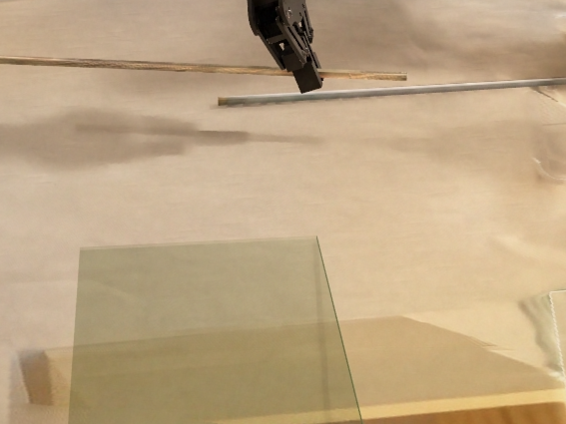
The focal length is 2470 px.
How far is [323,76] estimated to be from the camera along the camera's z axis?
1673 mm

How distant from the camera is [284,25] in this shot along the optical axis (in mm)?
1623

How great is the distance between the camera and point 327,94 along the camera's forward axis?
1746 millimetres

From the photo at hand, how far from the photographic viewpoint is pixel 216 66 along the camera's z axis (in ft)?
5.524

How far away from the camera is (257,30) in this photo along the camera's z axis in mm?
1619

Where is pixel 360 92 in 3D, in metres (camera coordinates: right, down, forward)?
(0.055, -0.085, 1.748)

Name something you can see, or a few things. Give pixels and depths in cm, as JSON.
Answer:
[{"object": "thin beige strip", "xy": [88, 63], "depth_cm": 169.7}]

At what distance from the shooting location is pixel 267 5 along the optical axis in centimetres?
163.2

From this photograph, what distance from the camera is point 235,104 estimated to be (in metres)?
1.742

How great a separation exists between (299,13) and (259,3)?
0.110 ft

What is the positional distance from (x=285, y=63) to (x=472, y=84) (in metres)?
0.170

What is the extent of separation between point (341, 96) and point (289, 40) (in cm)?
12.9

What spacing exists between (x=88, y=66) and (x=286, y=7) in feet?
0.526

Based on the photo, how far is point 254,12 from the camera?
162.5cm

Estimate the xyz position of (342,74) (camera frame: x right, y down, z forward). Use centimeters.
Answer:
(4.0, -9.3, 167.0)
